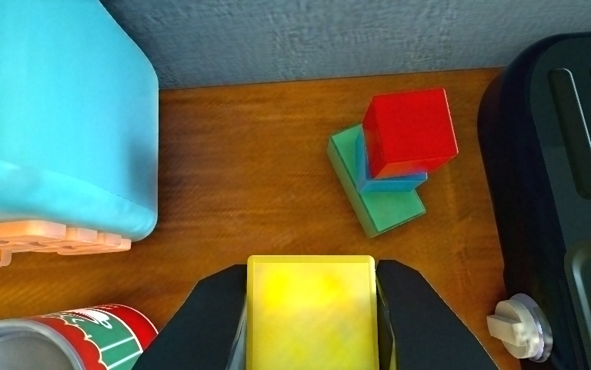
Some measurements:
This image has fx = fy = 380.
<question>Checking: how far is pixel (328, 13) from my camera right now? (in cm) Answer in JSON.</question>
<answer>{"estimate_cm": 19.5}</answer>
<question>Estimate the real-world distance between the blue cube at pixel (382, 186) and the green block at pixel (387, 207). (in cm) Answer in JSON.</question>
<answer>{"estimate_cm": 1.8}</answer>
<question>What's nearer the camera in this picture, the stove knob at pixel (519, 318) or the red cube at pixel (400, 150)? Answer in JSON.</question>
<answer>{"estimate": "red cube"}</answer>
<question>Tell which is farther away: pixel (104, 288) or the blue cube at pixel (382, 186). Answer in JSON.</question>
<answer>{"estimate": "pixel (104, 288)"}</answer>
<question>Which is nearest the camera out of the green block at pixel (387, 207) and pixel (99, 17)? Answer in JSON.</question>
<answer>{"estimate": "pixel (99, 17)"}</answer>
